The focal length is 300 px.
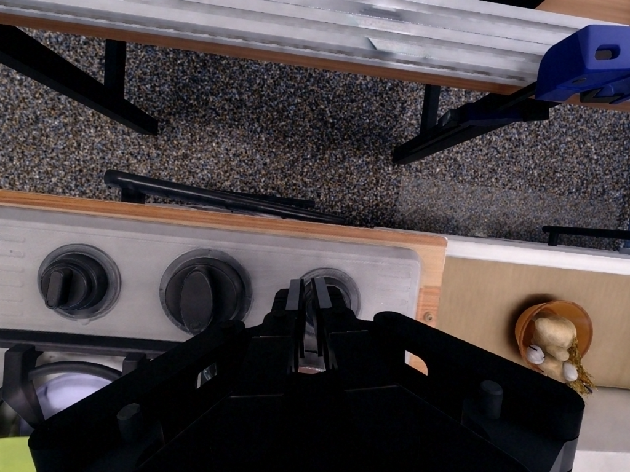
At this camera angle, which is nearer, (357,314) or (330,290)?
(330,290)

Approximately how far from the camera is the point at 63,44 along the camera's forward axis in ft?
2.186

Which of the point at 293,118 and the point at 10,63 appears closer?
the point at 10,63

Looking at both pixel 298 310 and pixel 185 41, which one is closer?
pixel 298 310

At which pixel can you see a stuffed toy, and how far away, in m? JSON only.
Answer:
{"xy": [558, 354], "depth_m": 0.286}

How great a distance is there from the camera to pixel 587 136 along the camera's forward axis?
2.558ft

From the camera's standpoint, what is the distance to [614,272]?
0.249 metres

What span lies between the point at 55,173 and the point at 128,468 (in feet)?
2.805

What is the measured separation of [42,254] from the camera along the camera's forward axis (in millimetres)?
189

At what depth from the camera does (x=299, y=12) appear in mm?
182

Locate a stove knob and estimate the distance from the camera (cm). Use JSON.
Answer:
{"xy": [73, 274], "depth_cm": 17.7}

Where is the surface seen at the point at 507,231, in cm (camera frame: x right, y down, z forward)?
(50.3, -1.2, 78.6)

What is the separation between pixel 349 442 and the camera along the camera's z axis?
61mm

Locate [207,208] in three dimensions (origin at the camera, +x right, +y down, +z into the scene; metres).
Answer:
(-0.195, -0.050, 0.548)

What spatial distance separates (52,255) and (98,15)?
14.8cm

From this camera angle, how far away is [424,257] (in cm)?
22.1

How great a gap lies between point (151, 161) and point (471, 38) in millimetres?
703

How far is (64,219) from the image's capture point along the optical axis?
7.53 inches

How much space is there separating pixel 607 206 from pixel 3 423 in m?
1.170
